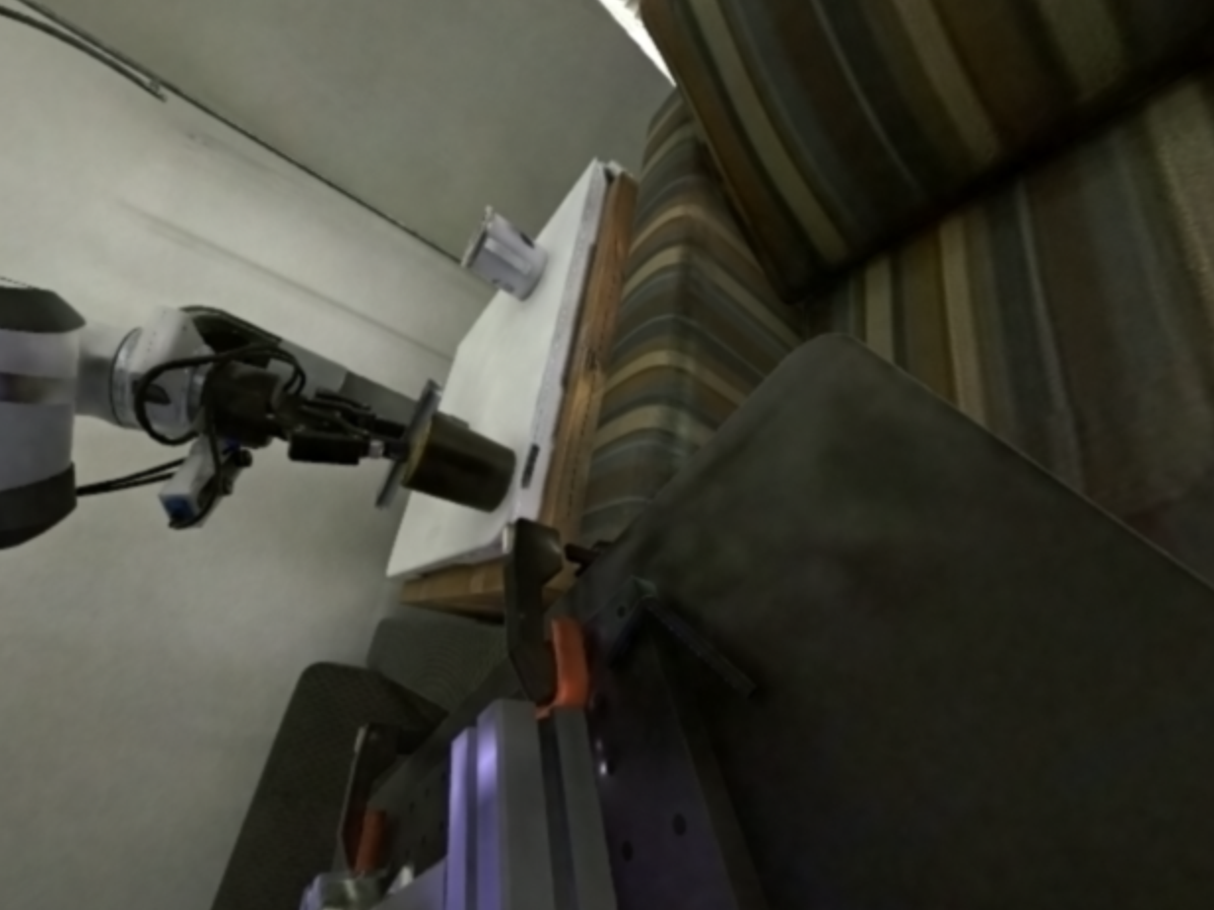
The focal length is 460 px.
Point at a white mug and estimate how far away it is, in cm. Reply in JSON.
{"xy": [501, 253], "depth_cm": 65.0}
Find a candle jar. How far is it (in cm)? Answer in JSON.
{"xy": [440, 459], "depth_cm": 47.5}
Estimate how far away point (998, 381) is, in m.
0.37
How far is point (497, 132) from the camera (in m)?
1.04
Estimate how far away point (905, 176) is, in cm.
43.5
